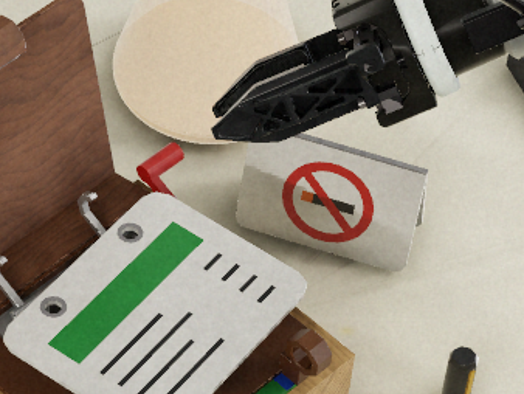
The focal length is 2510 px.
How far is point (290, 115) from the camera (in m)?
1.169
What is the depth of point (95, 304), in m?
1.123
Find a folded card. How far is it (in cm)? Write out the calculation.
Location: (292, 194)
Endpoints: (243, 171), (421, 223)
Size in the image = √((421 − 243)² + (223 − 171)²) = 185 px
Actual size ≈ 9.4 cm
Distance from the camera = focal length × actual size ÷ size in the image = 2510 × 9.4 ÷ 185 = 127.5 cm
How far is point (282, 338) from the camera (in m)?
1.151
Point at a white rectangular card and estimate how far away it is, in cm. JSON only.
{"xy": [152, 287], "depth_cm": 113.1}
